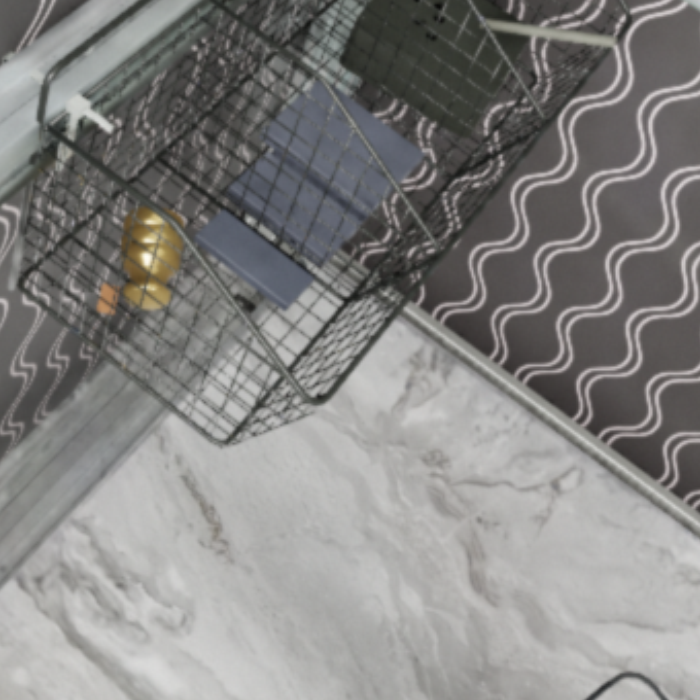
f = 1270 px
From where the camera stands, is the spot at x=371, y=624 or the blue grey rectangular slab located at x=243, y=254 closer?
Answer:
the blue grey rectangular slab located at x=243, y=254
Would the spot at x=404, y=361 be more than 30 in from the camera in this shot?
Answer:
yes
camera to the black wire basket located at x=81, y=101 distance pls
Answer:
roughly 19.3 in
